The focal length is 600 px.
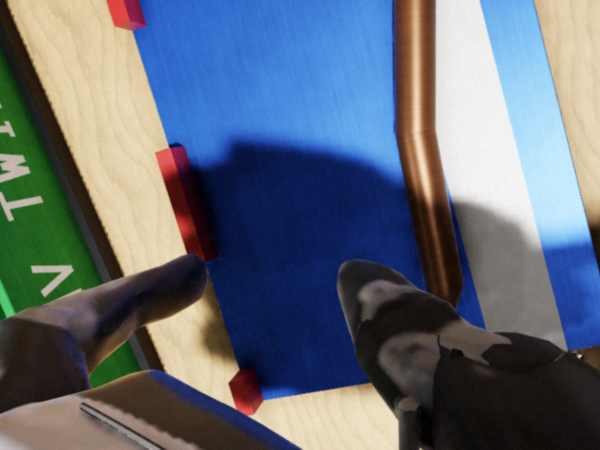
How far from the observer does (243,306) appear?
0.695 feet

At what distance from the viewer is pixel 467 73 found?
0.176 m

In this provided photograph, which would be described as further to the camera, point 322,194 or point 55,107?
point 55,107

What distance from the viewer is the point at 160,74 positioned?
0.204 meters

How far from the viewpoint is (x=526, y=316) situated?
0.184 metres

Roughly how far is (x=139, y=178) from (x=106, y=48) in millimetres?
48

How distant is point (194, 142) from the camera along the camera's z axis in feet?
0.674

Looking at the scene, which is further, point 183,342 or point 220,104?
point 183,342

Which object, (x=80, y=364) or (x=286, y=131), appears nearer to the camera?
(x=80, y=364)

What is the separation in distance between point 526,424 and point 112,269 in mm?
180

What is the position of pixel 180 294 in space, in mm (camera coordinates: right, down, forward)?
(-25, 15, 126)

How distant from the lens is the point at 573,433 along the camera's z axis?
78 mm

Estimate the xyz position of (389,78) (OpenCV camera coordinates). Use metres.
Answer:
(0.027, -0.045, 0.183)

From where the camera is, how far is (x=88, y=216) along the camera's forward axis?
0.740ft

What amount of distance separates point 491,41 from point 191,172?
0.344 ft

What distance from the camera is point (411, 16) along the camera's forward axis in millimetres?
166

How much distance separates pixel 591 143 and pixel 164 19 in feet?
0.468
